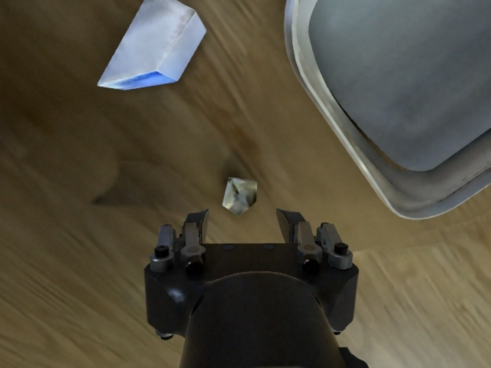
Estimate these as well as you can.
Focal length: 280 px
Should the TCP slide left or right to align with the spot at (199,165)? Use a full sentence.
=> With the gripper as reference, the spot at (199,165) sits to the left.
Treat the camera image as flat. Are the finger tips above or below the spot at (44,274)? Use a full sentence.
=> In the camera image, the finger tips are above the spot at (44,274).
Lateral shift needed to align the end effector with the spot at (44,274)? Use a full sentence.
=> To line the gripper up with the spot at (44,274), it needs to move 9.2 inches to the left.
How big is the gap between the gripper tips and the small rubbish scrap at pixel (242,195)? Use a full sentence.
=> The small rubbish scrap at pixel (242,195) lies roughly 1.8 inches from the fingertips.
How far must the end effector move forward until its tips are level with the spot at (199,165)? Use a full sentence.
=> For the fingertips to be even with the spot at (199,165), the arm must advance 2.7 inches.
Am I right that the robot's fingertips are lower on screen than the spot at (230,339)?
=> No.
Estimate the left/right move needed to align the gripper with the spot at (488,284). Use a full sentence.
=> The lateral shift required before the jaws line up with the spot at (488,284) is 12.7 inches to the right.
